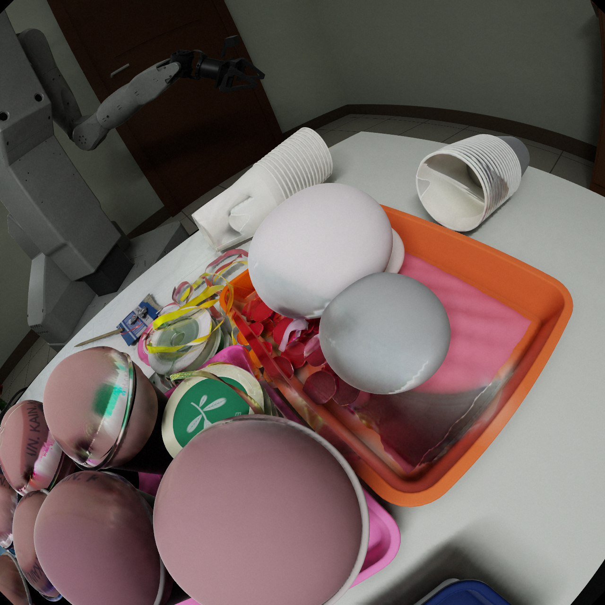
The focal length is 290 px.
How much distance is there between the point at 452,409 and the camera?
0.153 meters

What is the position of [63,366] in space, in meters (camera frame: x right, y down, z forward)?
(-0.133, 0.036, 0.119)

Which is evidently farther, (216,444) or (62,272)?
(62,272)

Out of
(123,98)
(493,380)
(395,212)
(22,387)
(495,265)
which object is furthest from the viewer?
(22,387)

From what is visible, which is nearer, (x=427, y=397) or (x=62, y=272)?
(x=427, y=397)

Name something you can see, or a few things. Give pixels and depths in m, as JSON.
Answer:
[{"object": "orange tray", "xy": [335, 419], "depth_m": 0.172}, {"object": "pink domed cup", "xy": [93, 431], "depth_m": 0.110}]

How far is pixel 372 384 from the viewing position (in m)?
0.137

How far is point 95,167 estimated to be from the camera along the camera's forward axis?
4.158 ft

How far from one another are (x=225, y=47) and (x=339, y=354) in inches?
29.39

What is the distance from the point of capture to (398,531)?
10.4 cm

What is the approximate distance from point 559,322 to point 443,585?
0.166m

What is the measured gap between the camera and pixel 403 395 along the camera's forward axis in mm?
167

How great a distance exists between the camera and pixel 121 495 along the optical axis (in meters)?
0.082

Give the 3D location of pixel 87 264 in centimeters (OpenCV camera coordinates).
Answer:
(-58.3, -10.2, 62.7)

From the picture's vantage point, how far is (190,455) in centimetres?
7.7

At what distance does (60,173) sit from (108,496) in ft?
2.748

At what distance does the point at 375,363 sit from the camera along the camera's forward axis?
0.131 meters

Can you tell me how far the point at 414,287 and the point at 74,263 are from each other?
853 mm
